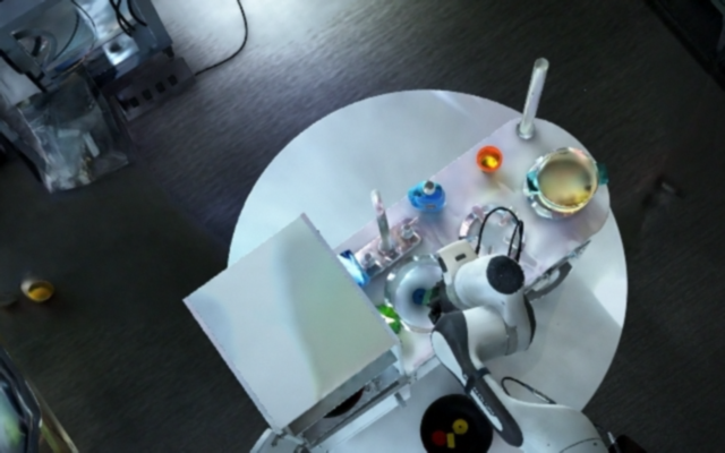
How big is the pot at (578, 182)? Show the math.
Real span ~ 13.2 cm
Edges: (542, 202), (588, 156)
Apparent span = sqrt((588 - 542)**2 + (202 - 156)**2) = 65 px
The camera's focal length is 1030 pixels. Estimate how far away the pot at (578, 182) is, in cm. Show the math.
Depth = focal length * real span / apparent span = 1030 * 13.2 / 65 = 209.2 cm
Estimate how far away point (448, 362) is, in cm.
176.4
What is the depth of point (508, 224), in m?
2.14
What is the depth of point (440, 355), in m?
1.77
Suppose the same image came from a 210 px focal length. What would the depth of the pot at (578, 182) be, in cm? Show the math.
Depth = focal length * real span / apparent span = 210 * 13.2 / 65 = 42.6 cm
